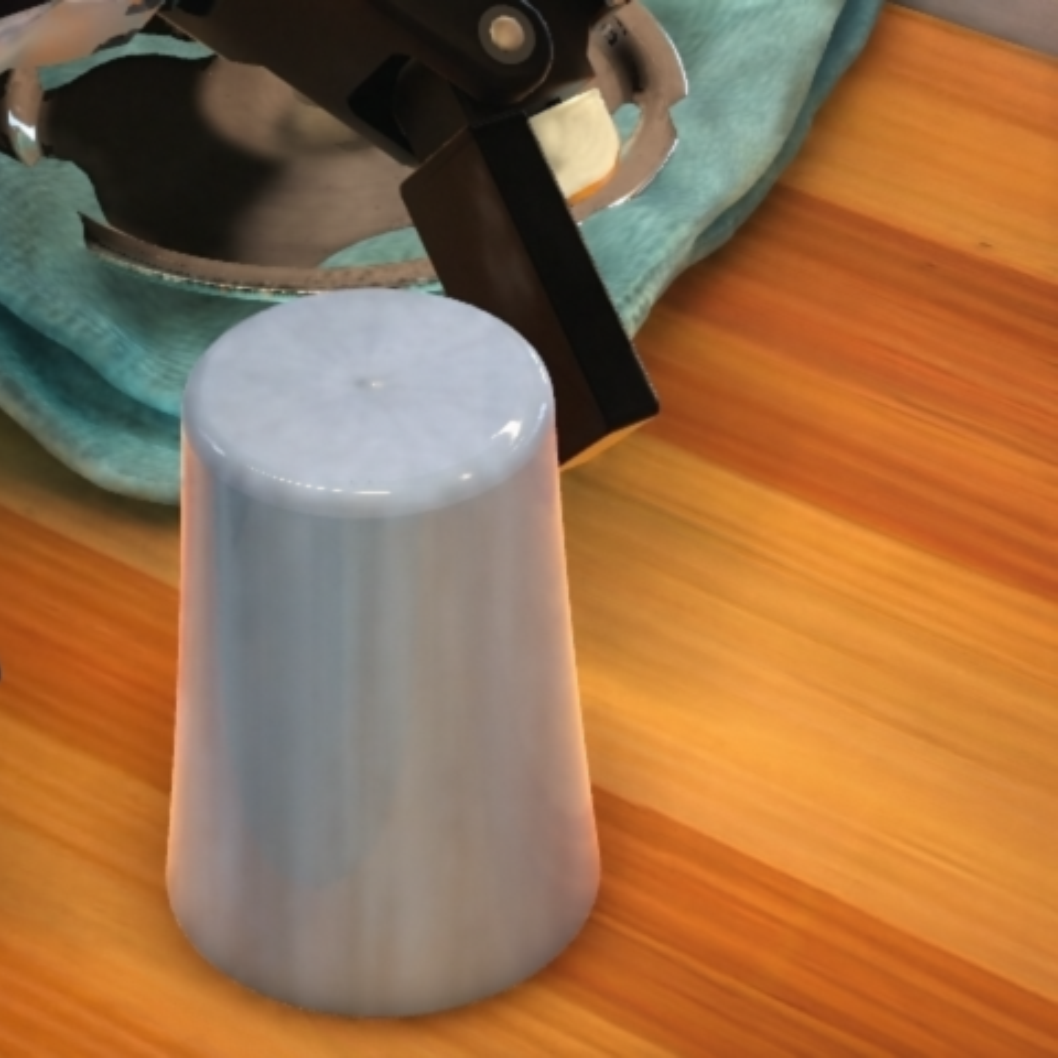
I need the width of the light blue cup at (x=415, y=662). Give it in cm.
4.2 cm
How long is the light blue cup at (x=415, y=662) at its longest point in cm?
7.8 cm
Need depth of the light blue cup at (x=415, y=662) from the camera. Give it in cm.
43.6 cm
